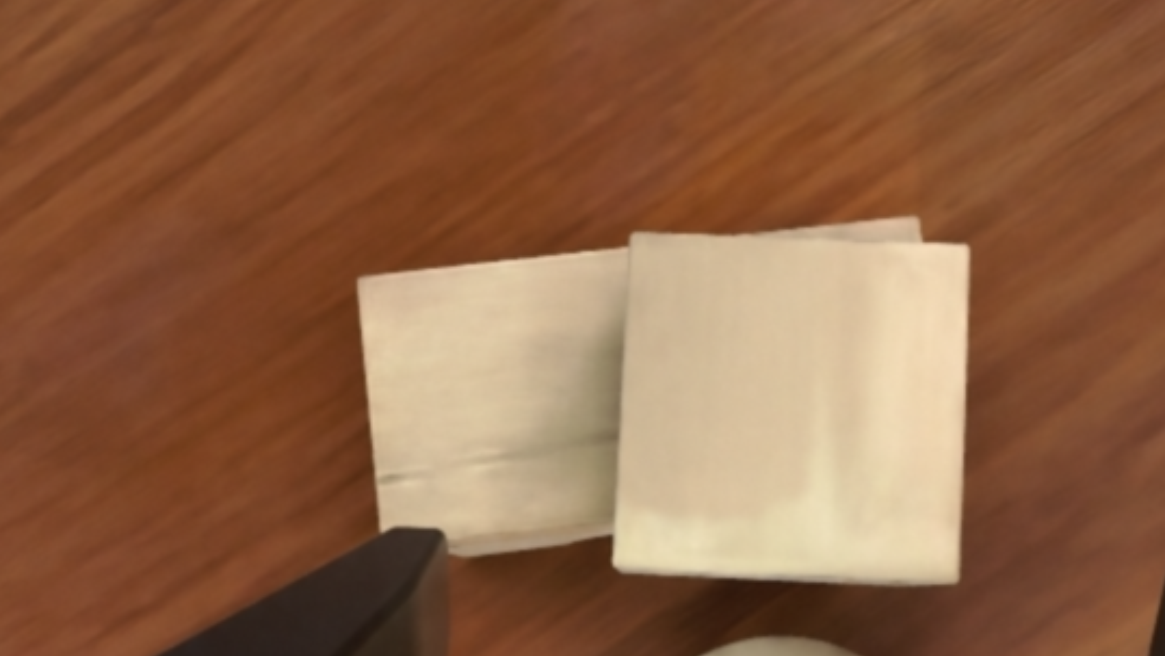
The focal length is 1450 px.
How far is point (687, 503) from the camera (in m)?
0.125
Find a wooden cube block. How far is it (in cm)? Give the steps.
Pixel: (782, 438)
Edges: (621, 403), (965, 416)
Apparent size = √((965 − 621)² + (416 − 403)²) = 344 px
Physical size ≈ 2.9 cm
Depth = focal length × physical size ÷ apparent size = 1450 × 2.9 ÷ 344 = 12.2 cm
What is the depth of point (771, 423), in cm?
12.5
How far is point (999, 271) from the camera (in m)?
0.196
